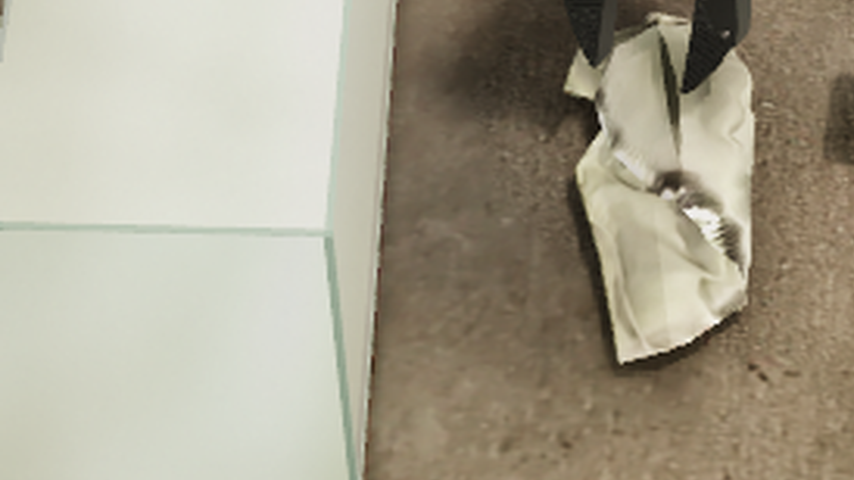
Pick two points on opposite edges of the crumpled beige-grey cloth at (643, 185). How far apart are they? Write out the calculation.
Physical span ~ 10.7 cm
Opposite edges: (580, 193), (750, 174)
Span in pixels = sqrt((750 - 580)**2 + (193 - 174)**2) = 171 px
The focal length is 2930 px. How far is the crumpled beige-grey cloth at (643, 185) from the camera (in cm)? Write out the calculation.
Distance from the camera = focal length * physical span / span in pixels = 2930 * 10.7 / 171 = 183.3 cm
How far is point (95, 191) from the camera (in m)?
1.83
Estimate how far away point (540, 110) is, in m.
1.90
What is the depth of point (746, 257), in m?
1.82
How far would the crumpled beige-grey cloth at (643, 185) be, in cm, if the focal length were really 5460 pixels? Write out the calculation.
Distance from the camera = focal length * physical span / span in pixels = 5460 * 10.7 / 171 = 341.6 cm
